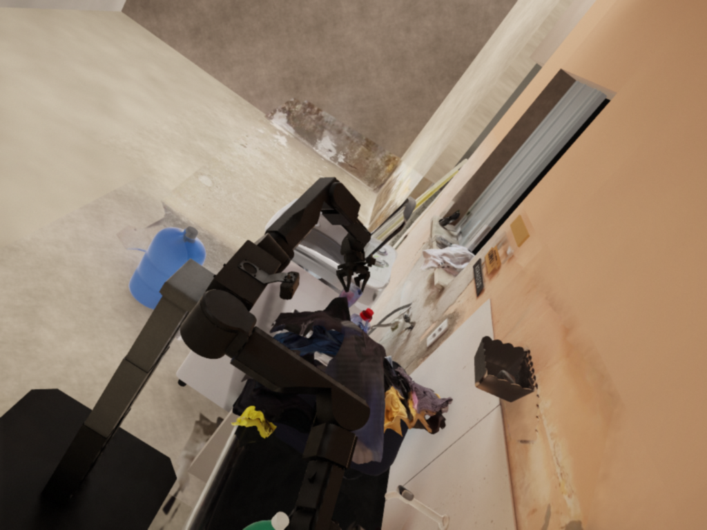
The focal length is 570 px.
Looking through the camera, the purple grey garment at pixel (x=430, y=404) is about 1.69 meters away.
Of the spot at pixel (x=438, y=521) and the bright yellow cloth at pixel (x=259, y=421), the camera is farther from the bright yellow cloth at pixel (x=259, y=421).
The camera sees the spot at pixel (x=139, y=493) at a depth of 1.97 meters.
